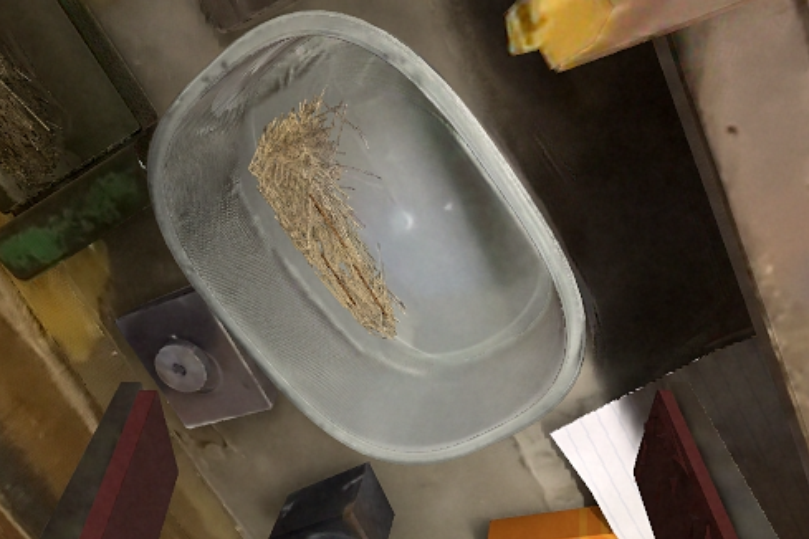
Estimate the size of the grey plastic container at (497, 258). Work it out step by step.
Physical size ≈ 15.0 cm
Opposite edges: (220, 51), (509, 436)
Size in pixels = √((509 - 220)² + (436 - 51)²) = 481 px
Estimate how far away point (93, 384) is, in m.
0.338
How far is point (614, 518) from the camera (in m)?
0.308
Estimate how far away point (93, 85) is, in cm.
29.1
